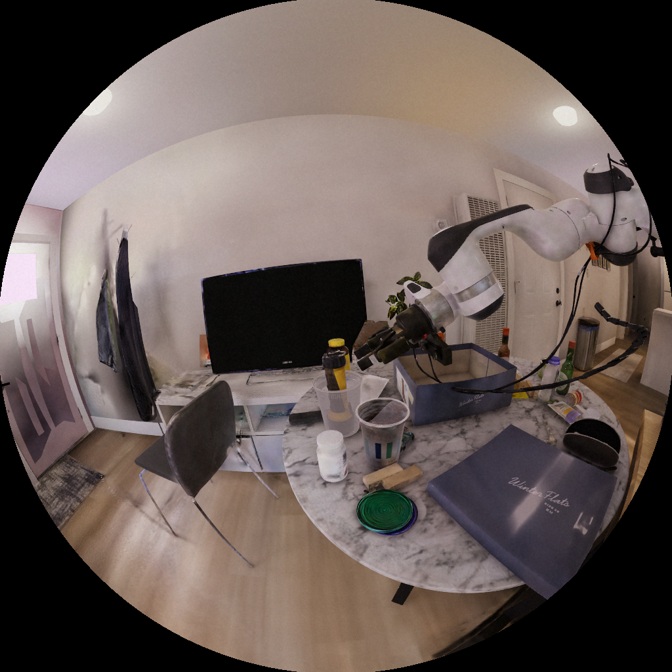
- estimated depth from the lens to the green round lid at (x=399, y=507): 29.8 cm
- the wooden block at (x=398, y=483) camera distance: 34.5 cm
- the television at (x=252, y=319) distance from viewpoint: 124.0 cm
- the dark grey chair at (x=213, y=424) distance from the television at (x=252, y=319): 66.1 cm
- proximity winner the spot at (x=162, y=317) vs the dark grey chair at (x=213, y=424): the dark grey chair at (x=213, y=424)
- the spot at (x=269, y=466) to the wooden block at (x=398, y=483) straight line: 106.3 cm
